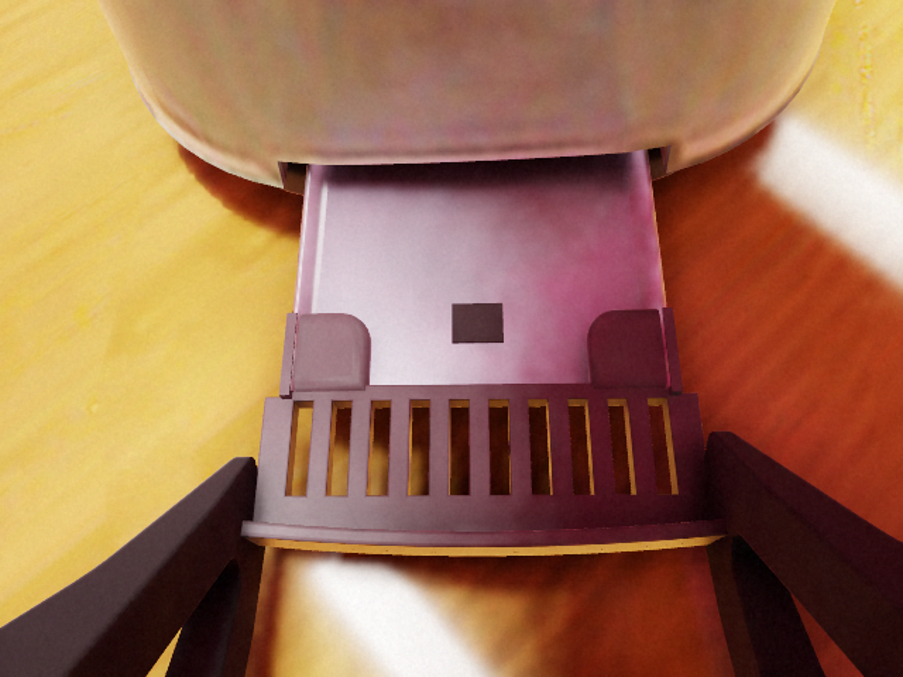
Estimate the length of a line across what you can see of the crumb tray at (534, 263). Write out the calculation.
Real size ≈ 6.2 cm
Edge pixels: (282, 365), (677, 349)
Size in the image = √((677 − 282)² + (365 − 349)²) = 395 px
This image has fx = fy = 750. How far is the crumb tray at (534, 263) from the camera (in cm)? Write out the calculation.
Distance = focal length × real size / size in the image = 750 × 6.2 / 395 = 11.8 cm
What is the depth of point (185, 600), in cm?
8.6
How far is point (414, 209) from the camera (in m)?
0.13
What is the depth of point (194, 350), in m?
0.14
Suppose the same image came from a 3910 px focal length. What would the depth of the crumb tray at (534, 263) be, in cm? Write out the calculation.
Distance = focal length × real size / size in the image = 3910 × 6.2 / 395 = 61.4 cm
